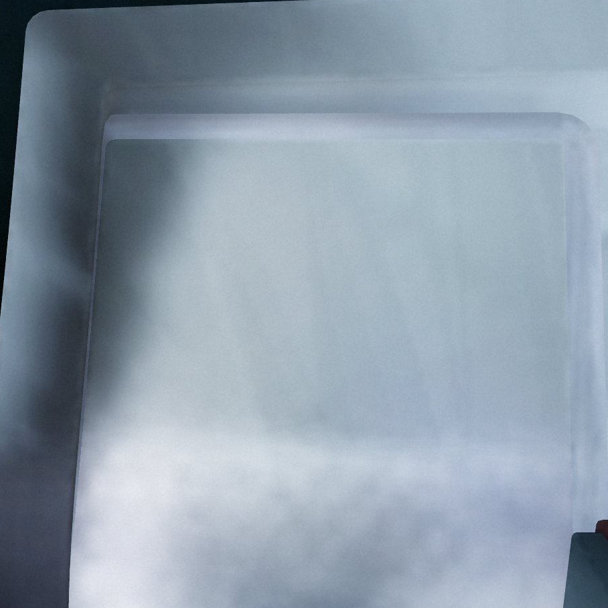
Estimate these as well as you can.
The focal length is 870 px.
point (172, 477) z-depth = 13 centimetres
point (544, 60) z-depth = 14 centimetres
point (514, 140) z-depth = 14 centimetres
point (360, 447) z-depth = 13 centimetres
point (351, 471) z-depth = 13 centimetres
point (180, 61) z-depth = 15 centimetres
